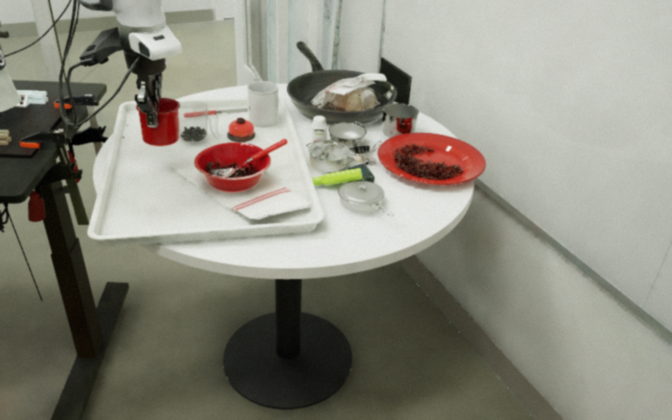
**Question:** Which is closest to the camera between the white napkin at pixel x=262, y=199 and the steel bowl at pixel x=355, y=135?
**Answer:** the white napkin

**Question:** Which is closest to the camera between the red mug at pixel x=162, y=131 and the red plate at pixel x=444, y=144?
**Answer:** the red mug

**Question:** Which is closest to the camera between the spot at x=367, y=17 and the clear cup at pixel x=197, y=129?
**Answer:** the clear cup at pixel x=197, y=129

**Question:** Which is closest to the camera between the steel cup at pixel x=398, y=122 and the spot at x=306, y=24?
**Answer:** the steel cup at pixel x=398, y=122

